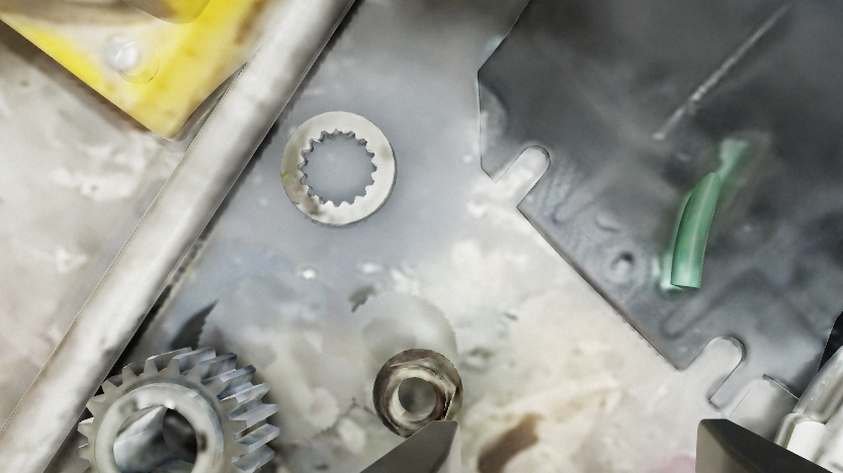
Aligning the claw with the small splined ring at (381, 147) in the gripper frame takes 4.3 cm left and 4.0 cm up.
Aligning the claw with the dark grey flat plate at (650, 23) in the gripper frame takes 2.1 cm right and 6.8 cm up.
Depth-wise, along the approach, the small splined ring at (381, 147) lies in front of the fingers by 7.5 cm.
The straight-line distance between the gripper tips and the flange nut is 6.9 cm.
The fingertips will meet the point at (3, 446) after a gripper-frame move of 12.6 cm left, 2.5 cm down and 4.7 cm forward.
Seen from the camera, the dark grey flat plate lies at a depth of 16.7 cm.
